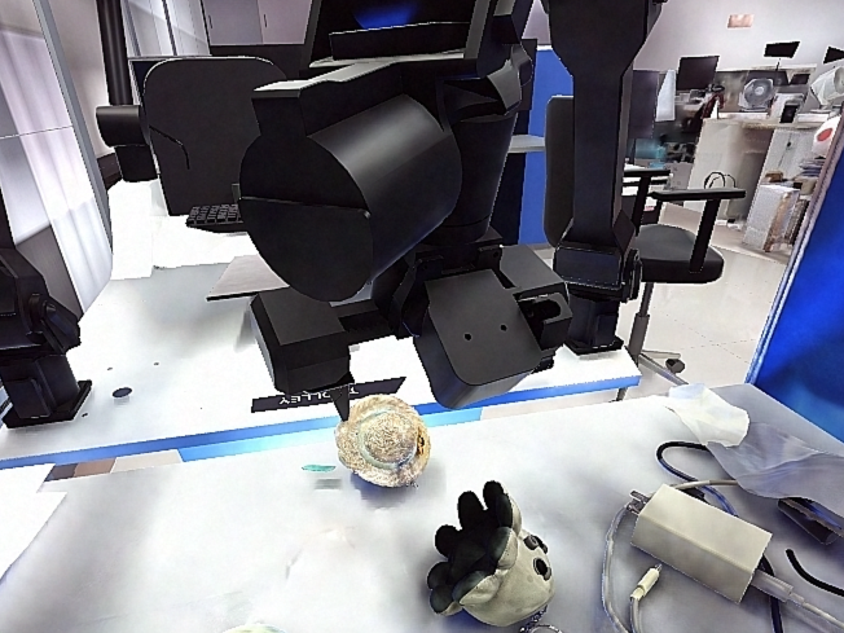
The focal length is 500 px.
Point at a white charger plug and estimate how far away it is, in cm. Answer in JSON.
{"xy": [730, 548], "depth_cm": 30.9}
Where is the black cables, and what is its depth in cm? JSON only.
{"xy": [774, 614], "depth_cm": 29.9}
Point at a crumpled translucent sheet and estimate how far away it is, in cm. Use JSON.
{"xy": [707, 416], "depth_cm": 41.6}
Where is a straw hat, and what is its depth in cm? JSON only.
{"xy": [379, 445], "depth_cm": 37.6}
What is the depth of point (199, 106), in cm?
154.8
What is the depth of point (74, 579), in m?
0.341
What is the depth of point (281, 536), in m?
0.368
